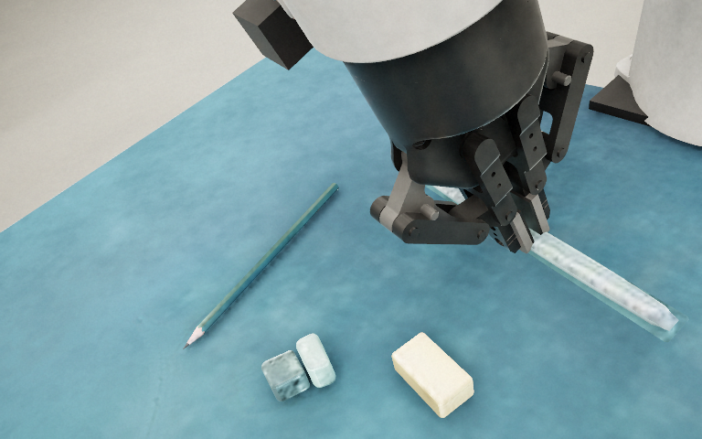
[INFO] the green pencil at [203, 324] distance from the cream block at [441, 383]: 166 millimeters
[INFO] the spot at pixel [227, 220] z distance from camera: 477 millimeters
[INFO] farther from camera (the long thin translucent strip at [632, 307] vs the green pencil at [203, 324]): the green pencil
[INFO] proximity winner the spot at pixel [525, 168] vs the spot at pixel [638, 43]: the spot at pixel [525, 168]
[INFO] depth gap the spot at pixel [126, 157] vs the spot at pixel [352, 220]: 136 millimeters
